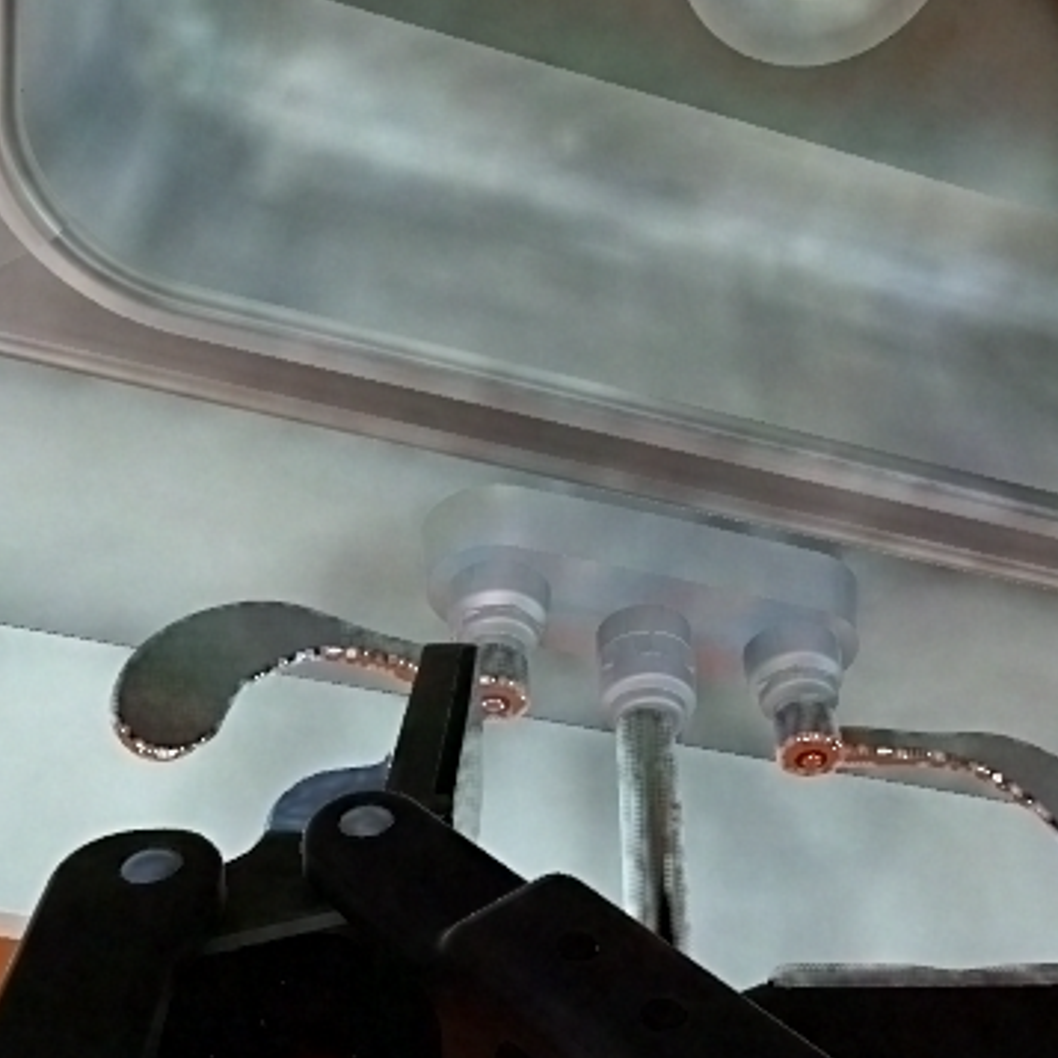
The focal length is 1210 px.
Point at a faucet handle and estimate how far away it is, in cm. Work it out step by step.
Position in the image: (200, 677)
Endpoints: (106, 711), (360, 628)
Apparent size = √((360 − 106)² + (711 − 628)²) = 267 px
True size ≈ 7.4 cm
Distance = focal length × true size / apparent size = 1210 × 7.4 / 267 = 33.5 cm
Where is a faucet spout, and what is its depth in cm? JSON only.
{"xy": [641, 869], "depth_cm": 33.1}
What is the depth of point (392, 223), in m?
0.390
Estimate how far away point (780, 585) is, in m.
0.394
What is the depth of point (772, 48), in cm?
40.8
